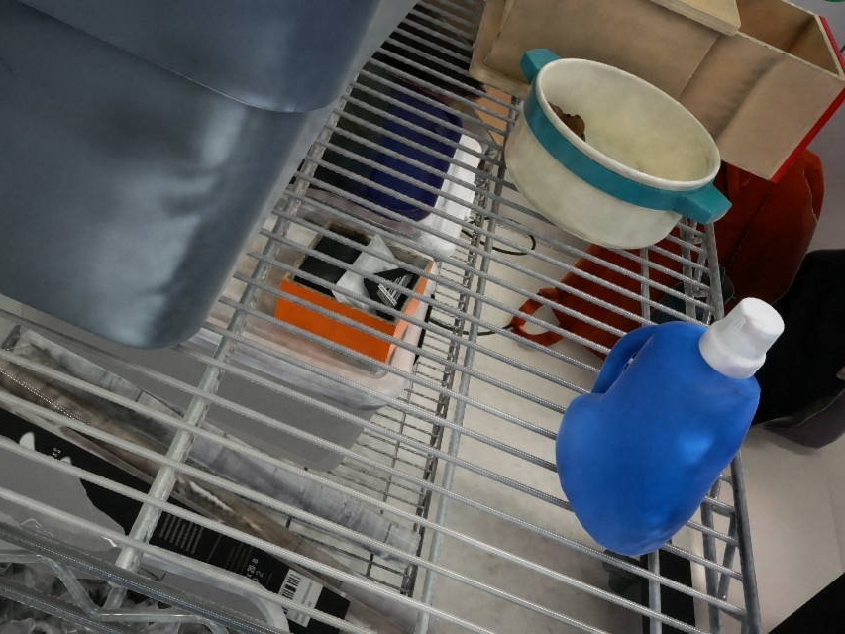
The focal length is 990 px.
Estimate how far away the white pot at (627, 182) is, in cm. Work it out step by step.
True span ≈ 12.4 cm
Opposite edges: (511, 130), (712, 183)
Span in pixels = √((712 - 511)² + (183 - 130)²) = 208 px
Distance = focal length · true span / span in pixels = 990 · 12.4 / 208 = 59.0 cm
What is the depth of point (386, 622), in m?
1.004
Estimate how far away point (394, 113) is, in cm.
133.8
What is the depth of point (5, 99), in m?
0.342
